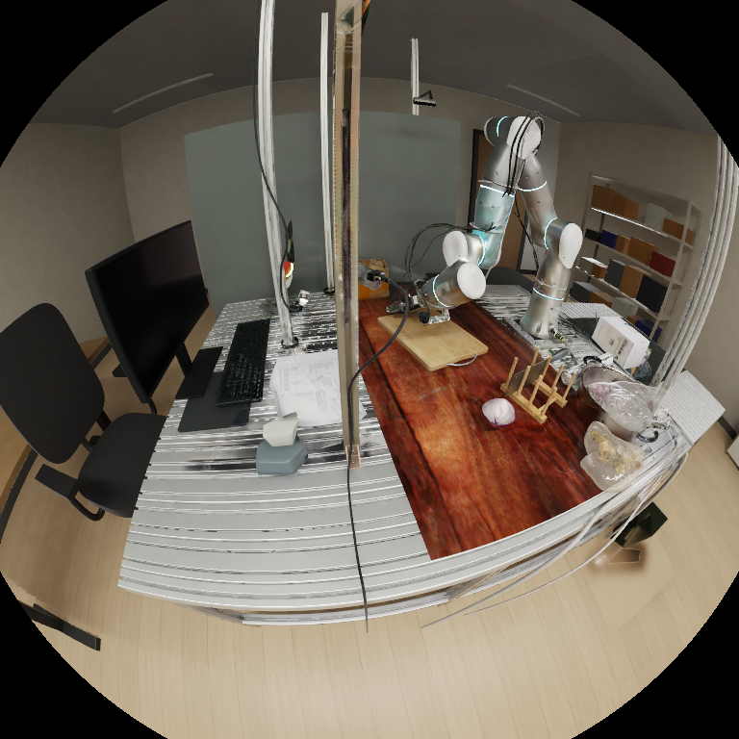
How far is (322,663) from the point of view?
0.65 meters

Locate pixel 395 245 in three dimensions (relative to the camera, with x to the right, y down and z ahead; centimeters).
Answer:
(12.2, -57.1, 125.5)

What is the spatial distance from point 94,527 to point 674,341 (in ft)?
8.92

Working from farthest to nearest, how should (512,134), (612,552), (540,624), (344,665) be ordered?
1. (612,552)
2. (540,624)
3. (344,665)
4. (512,134)

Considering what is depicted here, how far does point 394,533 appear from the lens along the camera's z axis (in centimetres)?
43.9

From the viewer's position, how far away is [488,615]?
2.548 ft

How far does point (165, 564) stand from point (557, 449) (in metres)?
0.85

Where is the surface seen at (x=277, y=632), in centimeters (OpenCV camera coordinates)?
(-34.7, 99.5, 73.7)

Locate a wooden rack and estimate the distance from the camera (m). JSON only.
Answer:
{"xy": [514, 395], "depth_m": 0.691}

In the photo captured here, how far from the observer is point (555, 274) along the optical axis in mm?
800

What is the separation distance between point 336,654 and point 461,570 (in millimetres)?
808

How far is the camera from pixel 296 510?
0.48 m

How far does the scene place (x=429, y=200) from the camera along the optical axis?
114.5 cm

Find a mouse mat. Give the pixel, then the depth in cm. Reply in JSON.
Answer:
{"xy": [208, 418], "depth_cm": 64.8}

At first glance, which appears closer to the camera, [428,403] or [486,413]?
[486,413]

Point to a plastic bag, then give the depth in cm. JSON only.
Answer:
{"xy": [620, 458], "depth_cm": 43.5}

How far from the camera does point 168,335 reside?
64.6 cm

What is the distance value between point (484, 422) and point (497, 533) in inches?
10.90

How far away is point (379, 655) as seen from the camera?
683mm

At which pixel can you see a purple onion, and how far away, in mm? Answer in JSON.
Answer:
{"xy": [494, 410], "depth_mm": 617}

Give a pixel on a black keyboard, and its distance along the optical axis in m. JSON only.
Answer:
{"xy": [247, 340], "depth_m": 0.912}

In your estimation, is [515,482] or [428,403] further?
[428,403]
